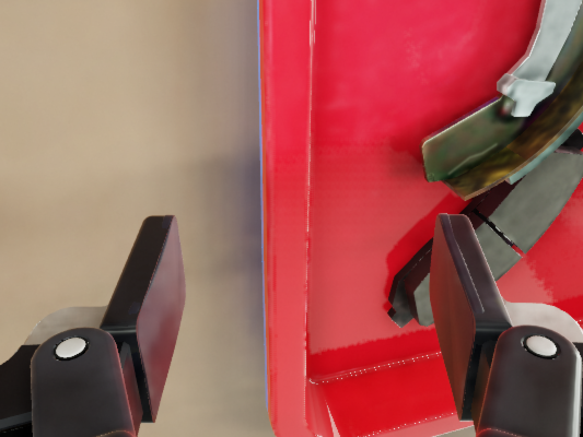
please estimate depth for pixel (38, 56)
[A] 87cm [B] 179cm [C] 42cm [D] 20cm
D
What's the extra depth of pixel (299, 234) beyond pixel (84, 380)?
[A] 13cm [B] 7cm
A
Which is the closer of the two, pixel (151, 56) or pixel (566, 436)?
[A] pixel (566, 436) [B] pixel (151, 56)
A
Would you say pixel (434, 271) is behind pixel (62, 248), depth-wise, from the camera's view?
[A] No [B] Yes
A
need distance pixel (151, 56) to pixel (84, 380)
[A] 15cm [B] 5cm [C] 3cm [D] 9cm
A
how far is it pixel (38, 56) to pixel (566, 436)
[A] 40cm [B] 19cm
B
